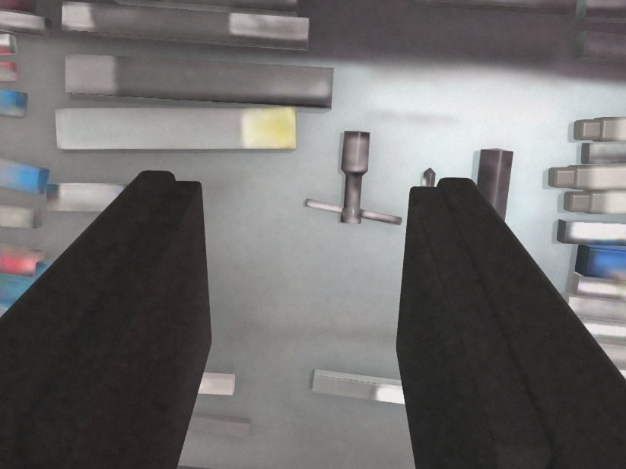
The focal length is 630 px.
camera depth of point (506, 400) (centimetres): 4
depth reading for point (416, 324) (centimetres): 6
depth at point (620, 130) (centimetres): 40
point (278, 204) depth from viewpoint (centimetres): 43
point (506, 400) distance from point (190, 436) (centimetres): 45
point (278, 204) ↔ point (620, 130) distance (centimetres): 22
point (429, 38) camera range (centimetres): 41
